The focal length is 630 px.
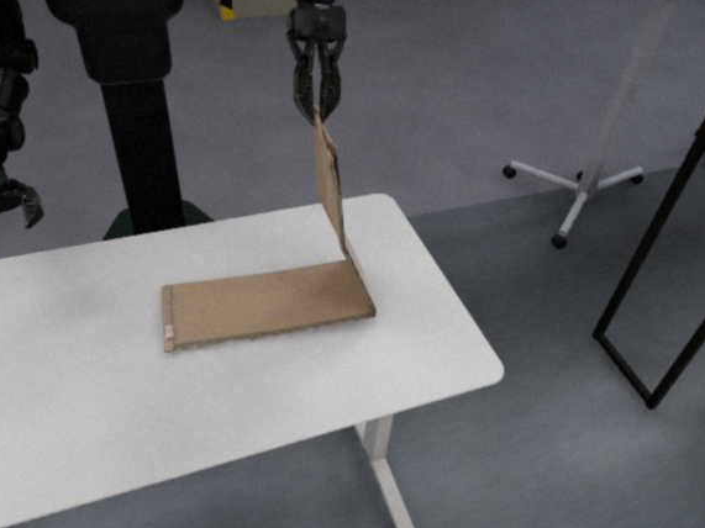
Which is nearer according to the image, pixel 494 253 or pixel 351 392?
pixel 351 392

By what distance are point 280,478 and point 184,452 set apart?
2.897 ft

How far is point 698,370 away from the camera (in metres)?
2.24

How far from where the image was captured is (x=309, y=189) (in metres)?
2.83

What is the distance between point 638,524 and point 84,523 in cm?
155.3

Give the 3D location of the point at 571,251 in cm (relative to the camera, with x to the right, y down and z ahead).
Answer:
(92.8, -5.5, 266.0)

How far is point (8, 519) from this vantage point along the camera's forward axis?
36.22 inches

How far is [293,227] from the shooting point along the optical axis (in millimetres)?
1435

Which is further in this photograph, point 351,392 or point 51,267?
point 51,267

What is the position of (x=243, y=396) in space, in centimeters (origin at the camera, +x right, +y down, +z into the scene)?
(-18.9, 23.1, 109.8)

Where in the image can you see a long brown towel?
(267, 310)

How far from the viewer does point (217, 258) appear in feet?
4.41

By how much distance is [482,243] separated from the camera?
2651 millimetres

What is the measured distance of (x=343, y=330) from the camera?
1222 millimetres

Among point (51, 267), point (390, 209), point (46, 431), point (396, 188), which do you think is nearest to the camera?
point (46, 431)

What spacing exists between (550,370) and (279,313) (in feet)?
4.27

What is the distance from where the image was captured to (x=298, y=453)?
189.5cm

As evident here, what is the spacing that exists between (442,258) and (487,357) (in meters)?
1.39
